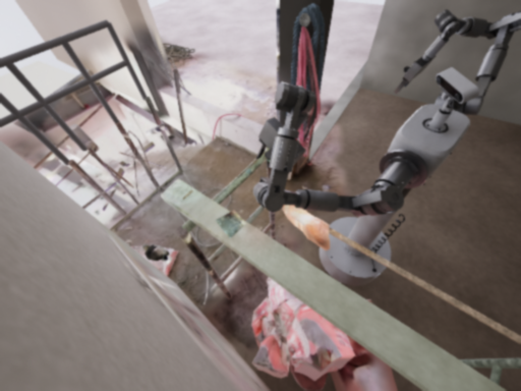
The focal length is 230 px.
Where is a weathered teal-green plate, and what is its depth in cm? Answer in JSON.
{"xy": [234, 221], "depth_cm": 89.4}
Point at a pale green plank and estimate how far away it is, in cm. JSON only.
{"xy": [332, 294], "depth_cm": 71.6}
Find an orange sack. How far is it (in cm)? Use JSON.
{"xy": [305, 223], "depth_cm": 137.8}
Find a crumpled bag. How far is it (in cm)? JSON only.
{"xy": [270, 347], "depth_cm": 119.5}
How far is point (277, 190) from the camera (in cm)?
71.1
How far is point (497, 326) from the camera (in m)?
1.027
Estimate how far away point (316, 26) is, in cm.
138.5
